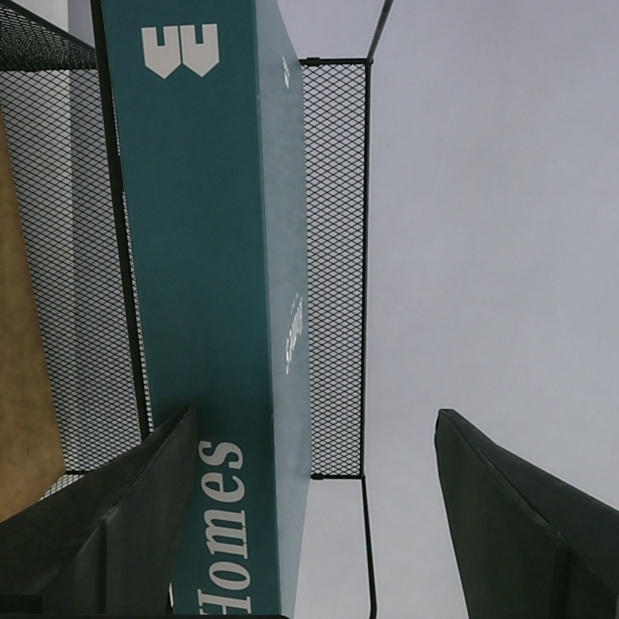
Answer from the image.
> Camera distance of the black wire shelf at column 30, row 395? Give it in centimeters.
32.0 centimeters.
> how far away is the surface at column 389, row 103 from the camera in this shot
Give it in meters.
0.424 meters.
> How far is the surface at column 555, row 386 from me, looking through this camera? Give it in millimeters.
423 millimeters.
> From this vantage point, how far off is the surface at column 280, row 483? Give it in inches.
6.6 inches.
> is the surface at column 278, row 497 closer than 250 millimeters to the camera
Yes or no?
Yes.
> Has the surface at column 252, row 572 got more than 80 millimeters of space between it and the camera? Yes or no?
Yes.
